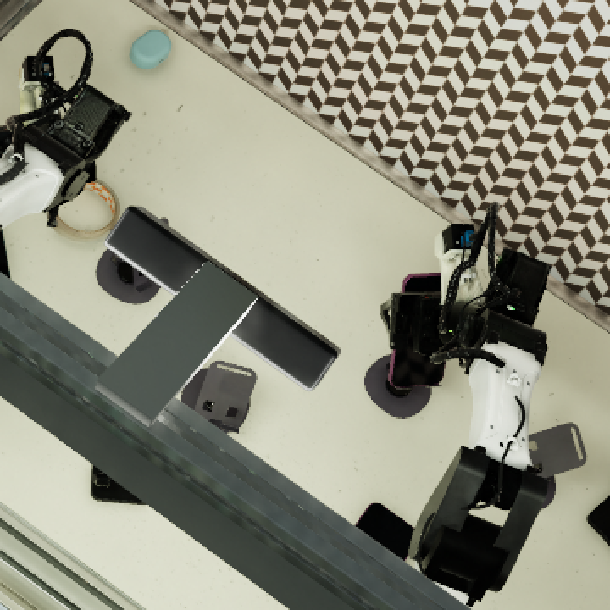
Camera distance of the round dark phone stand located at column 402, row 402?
2.20 m
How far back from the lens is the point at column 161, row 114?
2.32 m
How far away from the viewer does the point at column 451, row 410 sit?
2.22 m
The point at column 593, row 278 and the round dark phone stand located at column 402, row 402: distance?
0.34 m
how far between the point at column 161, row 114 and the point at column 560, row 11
0.55 m
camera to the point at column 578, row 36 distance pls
2.09 m
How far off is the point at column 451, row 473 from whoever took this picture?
1.68 m
